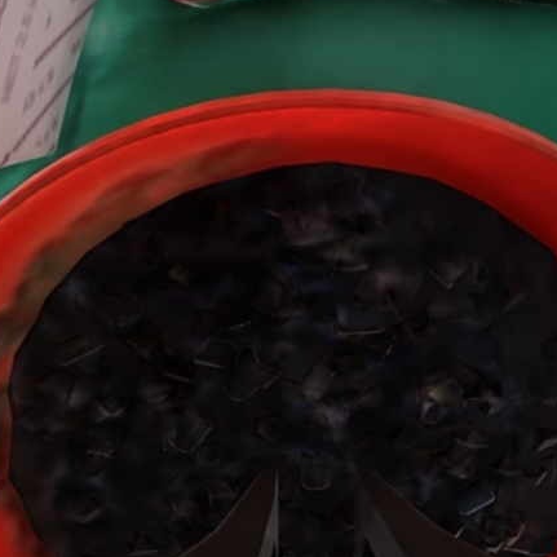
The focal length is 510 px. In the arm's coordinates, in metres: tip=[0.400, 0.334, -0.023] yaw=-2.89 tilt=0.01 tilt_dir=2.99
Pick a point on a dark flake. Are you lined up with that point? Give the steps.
Dark flake: pixel (356, 318)
Where the gripper would land: (314, 471)
Error right in the picture ~ 0.007 m
Error up in the picture ~ 0.039 m
Picture right, in the arm's axes = (cos(yaw), sin(yaw)) = (cos(-2.89), sin(-2.89)) = (-0.969, -0.249)
Picture up, in the arm's axes = (-sin(yaw), cos(yaw)) = (0.249, -0.969)
Move = error right * picture right + error up * picture up = 0.007 * (-0.969, -0.249) + 0.039 * (0.249, -0.969) = (0.003, -0.040) m
Goal = tip + move = (0.400, 0.334) + (0.003, -0.040) = (0.403, 0.294) m
Distance to move = sqrt(0.003**2 + (-0.040)**2) = 0.040 m
Lined up (within 0.02 m)? 0.040 >= 0.02, so no
